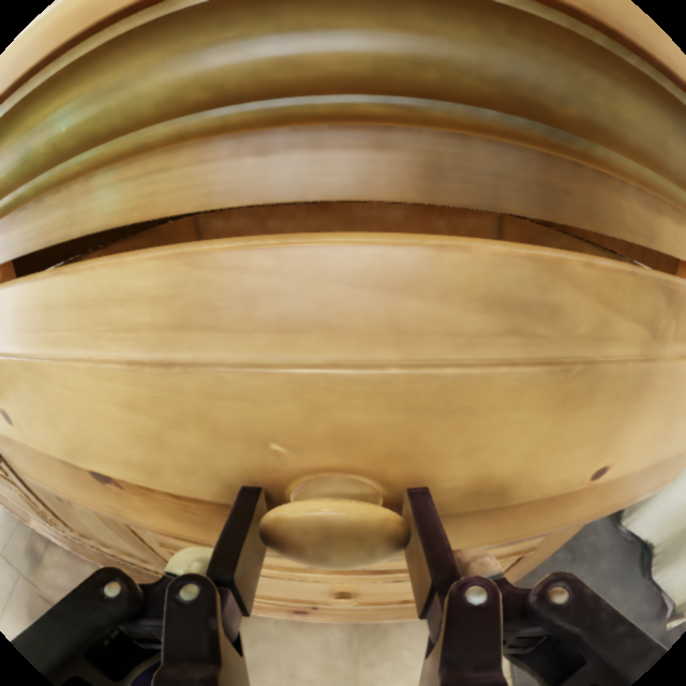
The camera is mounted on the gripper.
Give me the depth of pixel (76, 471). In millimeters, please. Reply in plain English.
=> Along the camera's viewing axis, pixel (76, 471) is 100 millimeters out.
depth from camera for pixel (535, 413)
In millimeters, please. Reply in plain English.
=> Pixel (535, 413) is at a depth of 71 millimeters.
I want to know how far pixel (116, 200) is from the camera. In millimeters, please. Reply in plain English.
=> The depth of pixel (116, 200) is 108 millimeters.
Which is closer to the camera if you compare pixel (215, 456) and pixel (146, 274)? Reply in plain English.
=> Looking at pixel (215, 456) and pixel (146, 274), what sits nearer the lens is pixel (146, 274).
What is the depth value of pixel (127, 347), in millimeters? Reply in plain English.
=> Looking through the camera, pixel (127, 347) is about 67 millimeters away.
